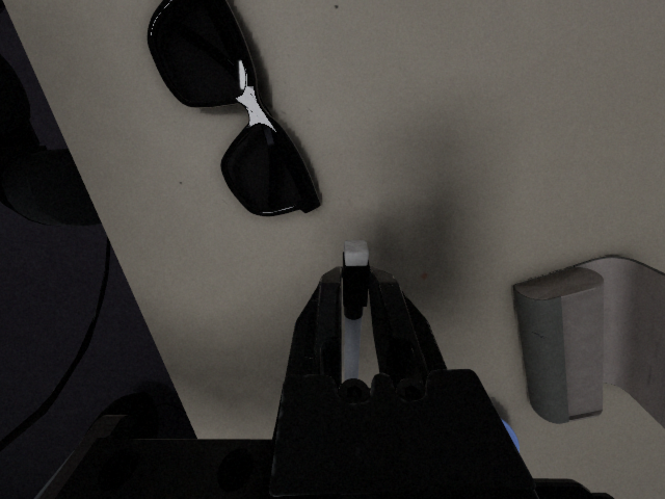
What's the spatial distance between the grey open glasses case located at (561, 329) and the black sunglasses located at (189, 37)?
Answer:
About 32.1 centimeters apart.
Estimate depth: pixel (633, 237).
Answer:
Close to 20.7 centimeters.
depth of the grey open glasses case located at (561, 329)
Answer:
20.4 centimeters, roughly.
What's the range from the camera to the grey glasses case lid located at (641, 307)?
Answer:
It's roughly 20.3 centimeters from the lens.
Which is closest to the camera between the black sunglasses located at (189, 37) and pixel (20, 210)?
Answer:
The closer one is the black sunglasses located at (189, 37).
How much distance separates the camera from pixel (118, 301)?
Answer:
It's roughly 114.7 centimeters from the lens.
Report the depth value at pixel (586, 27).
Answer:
15.5 centimeters or so.
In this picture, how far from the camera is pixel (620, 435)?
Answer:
30.2 centimeters or so.
